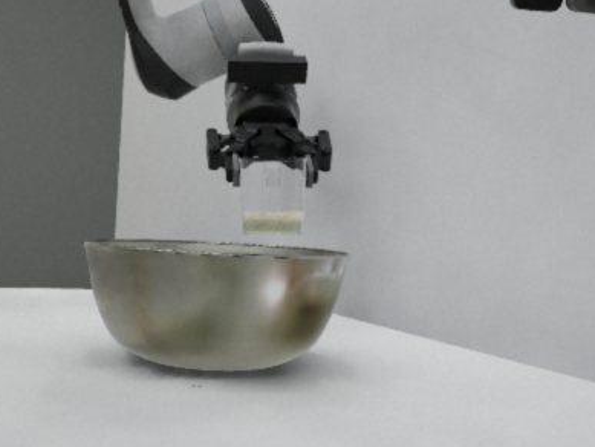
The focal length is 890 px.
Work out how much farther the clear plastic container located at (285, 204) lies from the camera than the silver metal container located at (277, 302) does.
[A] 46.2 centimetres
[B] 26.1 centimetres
B
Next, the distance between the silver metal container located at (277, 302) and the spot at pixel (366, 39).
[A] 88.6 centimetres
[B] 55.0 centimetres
B
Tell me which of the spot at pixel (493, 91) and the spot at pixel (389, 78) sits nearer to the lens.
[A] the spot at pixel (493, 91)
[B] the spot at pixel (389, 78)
A
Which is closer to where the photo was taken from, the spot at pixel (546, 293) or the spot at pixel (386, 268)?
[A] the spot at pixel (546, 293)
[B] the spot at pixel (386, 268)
A
